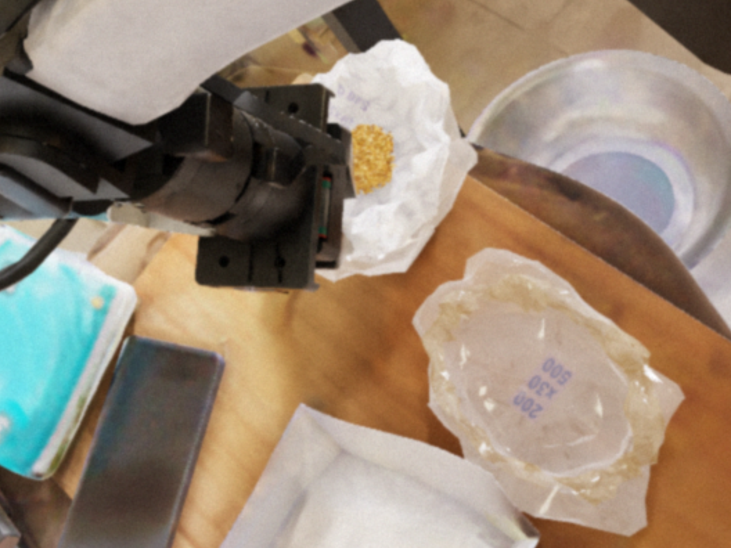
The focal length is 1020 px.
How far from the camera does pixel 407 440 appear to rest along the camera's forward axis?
21.73 inches

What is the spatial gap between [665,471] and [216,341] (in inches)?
11.14

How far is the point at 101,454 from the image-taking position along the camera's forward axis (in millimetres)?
647

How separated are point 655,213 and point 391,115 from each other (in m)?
0.771

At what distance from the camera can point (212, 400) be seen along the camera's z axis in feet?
2.083

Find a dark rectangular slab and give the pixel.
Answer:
(103, 543)

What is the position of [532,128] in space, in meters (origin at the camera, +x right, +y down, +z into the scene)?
(0.219, -0.192, 1.354)

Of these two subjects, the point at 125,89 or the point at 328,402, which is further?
the point at 328,402

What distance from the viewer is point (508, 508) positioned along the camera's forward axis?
0.520 m

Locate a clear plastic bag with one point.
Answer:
[554, 447]

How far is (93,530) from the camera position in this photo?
0.630m

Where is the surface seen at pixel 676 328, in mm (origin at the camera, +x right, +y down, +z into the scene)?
(164, 29, 550)

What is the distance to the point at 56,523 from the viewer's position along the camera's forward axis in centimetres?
66.8

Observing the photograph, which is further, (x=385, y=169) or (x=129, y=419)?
(x=129, y=419)

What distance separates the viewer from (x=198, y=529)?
2.015 feet

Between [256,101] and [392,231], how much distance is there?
8.08 inches

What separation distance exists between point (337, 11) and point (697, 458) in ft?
2.419

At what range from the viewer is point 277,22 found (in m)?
0.282

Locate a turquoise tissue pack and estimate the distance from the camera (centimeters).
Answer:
(72,316), 64.0 centimeters

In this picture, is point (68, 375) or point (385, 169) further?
point (68, 375)
